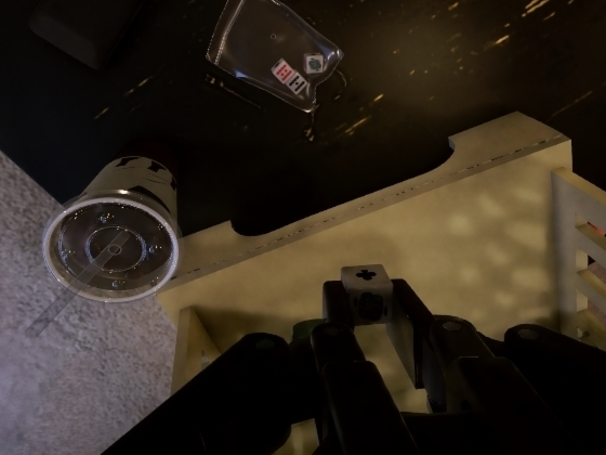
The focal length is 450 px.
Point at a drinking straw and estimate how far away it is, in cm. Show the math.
Position in the image: (71, 291)
Edges: (28, 336), (115, 243)
Apparent size = √((115 - 28)² + (336 - 243)²) = 127 px
Physical size ≈ 8.2 cm
Distance from the camera = focal length × physical size / apparent size = 450 × 8.2 / 127 = 29.1 cm
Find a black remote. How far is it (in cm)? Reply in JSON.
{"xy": [90, 22], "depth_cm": 36.4}
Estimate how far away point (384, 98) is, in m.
0.459
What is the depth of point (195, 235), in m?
0.491
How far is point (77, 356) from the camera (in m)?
1.045
